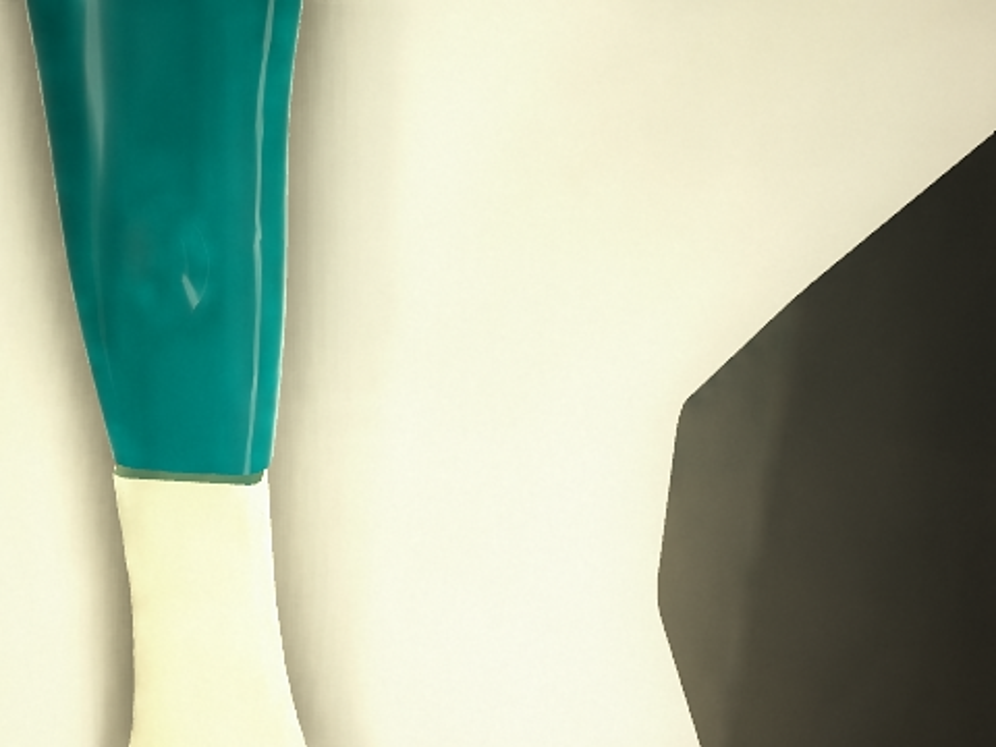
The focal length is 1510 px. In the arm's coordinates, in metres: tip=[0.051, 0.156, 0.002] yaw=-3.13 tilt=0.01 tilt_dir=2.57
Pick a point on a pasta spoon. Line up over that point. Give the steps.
Pasta spoon: at (167, 150)
Where the gripper would land: (273, 234)
Offset right in the picture ≈ -0.007 m
Offset up in the picture ≈ 0.006 m
Picture right, in the arm's axes = (cos(yaw), sin(yaw)) = (cos(-3.13), sin(-3.13)) = (-1.000, -0.012)
Picture up, in the arm's axes = (-sin(yaw), cos(yaw)) = (0.012, -1.000)
Move = offset right * picture right + offset up * picture up = -0.007 * (-1.000, -0.012) + 0.006 * (0.012, -1.000) = (0.007, -0.006) m
New position = tip + move = (0.051, 0.156) + (0.007, -0.006) = (0.058, 0.150) m
Distance to move = sqrt(0.007^2 + (-0.006)^2) = 0.009 m
Lined up already (within 0.02 m)? 0.009 < 0.02, so yes
